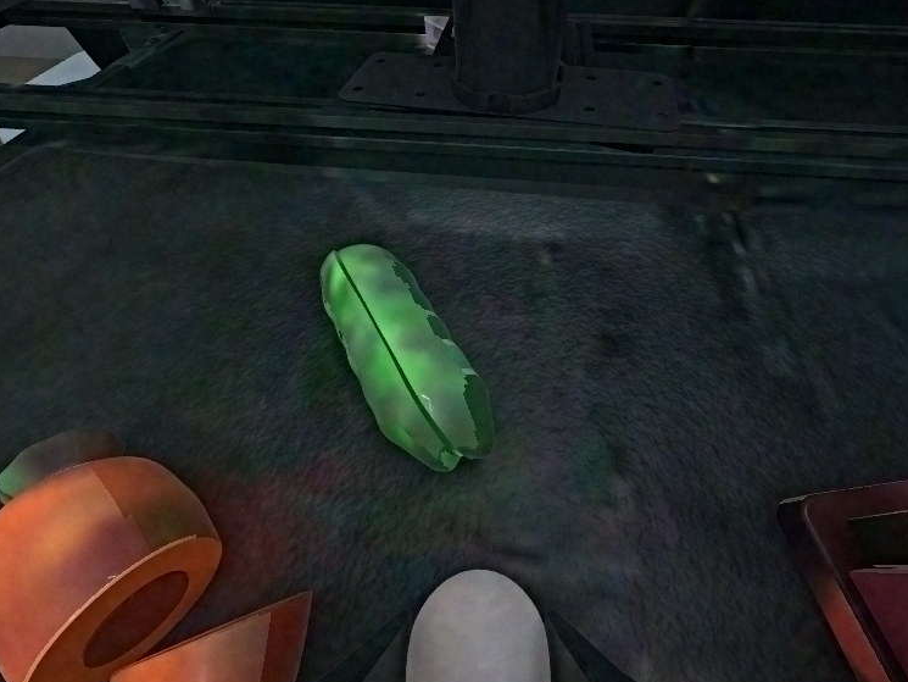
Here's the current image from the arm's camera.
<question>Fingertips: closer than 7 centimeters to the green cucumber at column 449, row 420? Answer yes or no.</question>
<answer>Yes.</answer>
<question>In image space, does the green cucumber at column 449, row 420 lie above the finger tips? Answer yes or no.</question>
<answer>Yes.</answer>
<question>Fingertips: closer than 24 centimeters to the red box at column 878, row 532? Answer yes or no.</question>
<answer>Yes.</answer>
